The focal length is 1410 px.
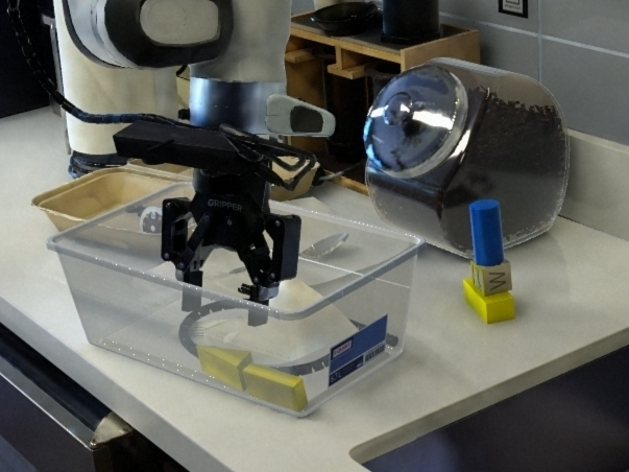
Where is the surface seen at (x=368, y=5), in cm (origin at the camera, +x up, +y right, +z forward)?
(28.5, 6.7, 174.1)

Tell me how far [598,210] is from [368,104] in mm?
407

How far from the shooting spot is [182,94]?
222.7 centimetres

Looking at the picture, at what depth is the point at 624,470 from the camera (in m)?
1.419

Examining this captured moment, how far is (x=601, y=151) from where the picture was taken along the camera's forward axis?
1553 mm

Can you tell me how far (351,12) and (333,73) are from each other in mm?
86

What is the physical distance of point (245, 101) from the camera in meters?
1.229

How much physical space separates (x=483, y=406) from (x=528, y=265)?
28.1cm

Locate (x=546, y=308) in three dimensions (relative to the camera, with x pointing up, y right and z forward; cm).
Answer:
(-7.3, 23.2, 141.3)

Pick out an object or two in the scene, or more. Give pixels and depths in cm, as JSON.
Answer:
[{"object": "black cylindrical holder", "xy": [407, 20], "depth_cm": 163.6}]

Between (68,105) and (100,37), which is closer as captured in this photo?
(100,37)

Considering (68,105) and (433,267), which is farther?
(433,267)

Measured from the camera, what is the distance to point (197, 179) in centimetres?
126.1

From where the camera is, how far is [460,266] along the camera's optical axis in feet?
4.998

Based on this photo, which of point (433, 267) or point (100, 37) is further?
point (433, 267)

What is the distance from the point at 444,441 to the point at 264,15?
0.409 metres

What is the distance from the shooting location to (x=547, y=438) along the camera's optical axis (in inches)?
52.57

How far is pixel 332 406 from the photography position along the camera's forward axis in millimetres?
1257
